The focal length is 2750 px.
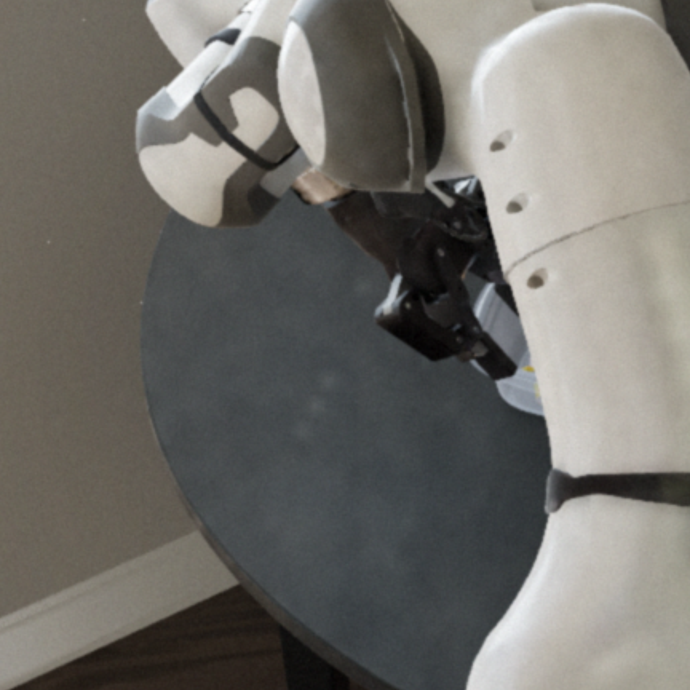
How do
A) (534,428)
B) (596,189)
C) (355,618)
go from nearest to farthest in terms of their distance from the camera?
1. (596,189)
2. (355,618)
3. (534,428)

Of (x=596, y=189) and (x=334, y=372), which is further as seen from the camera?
(x=334, y=372)

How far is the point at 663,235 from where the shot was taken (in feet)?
3.780

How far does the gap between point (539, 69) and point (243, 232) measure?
95.6cm

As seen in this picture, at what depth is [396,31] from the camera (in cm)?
124.0

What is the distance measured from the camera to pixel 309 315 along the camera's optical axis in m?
2.036

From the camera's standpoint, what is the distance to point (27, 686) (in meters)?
2.792

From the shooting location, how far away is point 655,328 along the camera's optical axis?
1.145m

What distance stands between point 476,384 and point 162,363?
9.17 inches

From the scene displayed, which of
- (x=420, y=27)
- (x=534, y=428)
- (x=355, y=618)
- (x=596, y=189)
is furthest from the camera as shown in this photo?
(x=534, y=428)

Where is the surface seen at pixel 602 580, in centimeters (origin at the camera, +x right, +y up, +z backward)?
(10.5, -9.6, -112.7)

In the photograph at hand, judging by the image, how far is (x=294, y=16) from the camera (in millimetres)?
1275

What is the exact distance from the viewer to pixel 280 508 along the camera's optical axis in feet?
6.161

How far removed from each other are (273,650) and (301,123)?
158.6 centimetres

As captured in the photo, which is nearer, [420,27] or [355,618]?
[420,27]

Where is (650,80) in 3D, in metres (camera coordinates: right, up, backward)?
(0.131, 0.113, -1.176)

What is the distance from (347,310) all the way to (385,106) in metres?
0.803

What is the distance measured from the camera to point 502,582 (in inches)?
71.12

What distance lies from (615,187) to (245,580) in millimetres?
739

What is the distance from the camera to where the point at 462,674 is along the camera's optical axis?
5.729ft

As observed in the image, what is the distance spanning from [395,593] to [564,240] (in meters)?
0.679

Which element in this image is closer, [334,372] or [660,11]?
[660,11]

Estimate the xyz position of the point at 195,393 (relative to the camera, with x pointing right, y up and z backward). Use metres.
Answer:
(-0.108, -0.035, -1.978)
